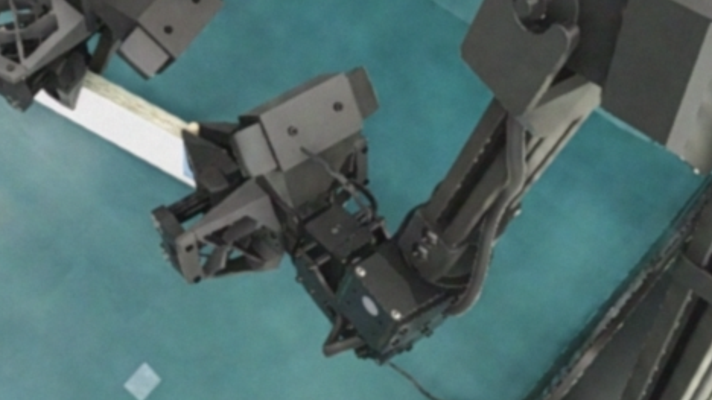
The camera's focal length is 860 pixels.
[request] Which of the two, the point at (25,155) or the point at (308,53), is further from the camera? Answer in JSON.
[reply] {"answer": "point at (308,53)"}
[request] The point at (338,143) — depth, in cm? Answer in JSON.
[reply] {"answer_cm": 47.9}
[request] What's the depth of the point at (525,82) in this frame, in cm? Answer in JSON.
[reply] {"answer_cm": 24.1}
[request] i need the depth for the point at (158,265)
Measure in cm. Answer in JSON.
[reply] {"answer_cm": 64.1}
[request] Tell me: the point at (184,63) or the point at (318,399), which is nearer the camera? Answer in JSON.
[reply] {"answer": "point at (318,399)"}
